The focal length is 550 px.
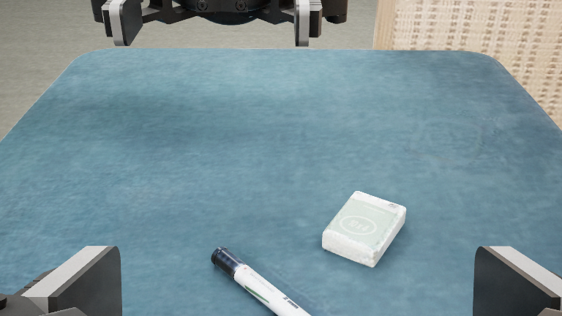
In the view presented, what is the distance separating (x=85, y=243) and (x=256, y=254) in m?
0.158

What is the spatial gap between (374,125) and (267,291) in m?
0.333

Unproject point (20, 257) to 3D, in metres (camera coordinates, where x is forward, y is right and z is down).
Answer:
(0.489, -0.232, 0.088)

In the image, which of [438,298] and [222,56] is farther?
[222,56]

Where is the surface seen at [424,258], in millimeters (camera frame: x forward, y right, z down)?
(488, 127, 89)

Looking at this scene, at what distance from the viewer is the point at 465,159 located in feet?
2.076

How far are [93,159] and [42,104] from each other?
0.181 m

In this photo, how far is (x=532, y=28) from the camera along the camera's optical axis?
0.950 meters

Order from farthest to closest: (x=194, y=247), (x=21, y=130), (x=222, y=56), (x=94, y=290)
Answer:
(x=222, y=56) > (x=21, y=130) > (x=194, y=247) > (x=94, y=290)

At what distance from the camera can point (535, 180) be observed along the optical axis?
0.595m

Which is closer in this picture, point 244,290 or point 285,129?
point 244,290

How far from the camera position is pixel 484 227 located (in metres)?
0.525

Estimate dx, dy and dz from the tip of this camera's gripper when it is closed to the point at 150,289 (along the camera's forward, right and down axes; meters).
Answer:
(0.317, -0.112, 0.078)

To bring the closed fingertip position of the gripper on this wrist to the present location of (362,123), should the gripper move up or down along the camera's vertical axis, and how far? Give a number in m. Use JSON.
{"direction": "up", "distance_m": 0.074}

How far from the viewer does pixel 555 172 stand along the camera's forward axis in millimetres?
608

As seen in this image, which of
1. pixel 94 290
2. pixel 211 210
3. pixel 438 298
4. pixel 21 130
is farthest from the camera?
pixel 21 130

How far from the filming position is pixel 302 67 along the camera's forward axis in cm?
86.8

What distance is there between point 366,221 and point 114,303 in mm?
392

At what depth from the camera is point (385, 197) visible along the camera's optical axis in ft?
1.861

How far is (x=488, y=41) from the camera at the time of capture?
3.164ft

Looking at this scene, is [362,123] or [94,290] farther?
[362,123]

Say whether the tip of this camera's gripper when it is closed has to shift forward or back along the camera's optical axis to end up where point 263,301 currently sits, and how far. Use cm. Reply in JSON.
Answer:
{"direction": "forward", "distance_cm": 29.4}

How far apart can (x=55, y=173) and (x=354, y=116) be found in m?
0.370

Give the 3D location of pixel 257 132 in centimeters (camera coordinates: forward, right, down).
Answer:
(68.6, -3.0, -3.1)

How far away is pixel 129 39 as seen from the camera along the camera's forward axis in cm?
28.4

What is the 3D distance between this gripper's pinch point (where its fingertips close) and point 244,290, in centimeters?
32.7

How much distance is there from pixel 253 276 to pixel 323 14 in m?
0.226
